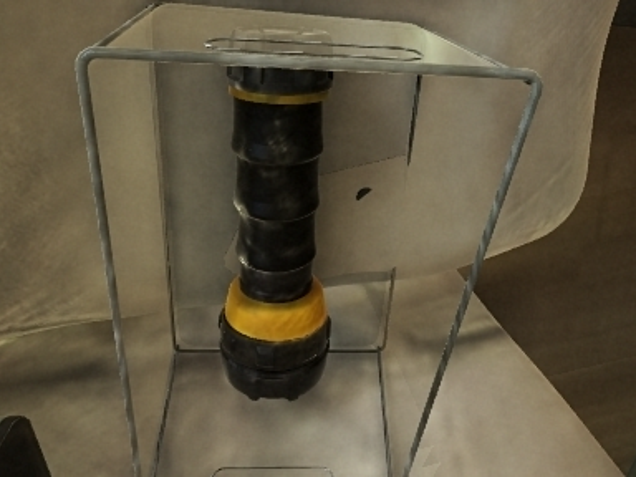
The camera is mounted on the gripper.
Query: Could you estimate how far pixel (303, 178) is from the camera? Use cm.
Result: 26.0 cm.
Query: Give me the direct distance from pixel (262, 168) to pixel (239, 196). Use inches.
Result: 0.9 in.
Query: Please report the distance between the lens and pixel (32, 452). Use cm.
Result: 7.1 cm.
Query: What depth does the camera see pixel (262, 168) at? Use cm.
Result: 25.2 cm.
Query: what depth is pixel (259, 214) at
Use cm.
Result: 26.1 cm.
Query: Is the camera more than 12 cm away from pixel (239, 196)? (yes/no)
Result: Yes.
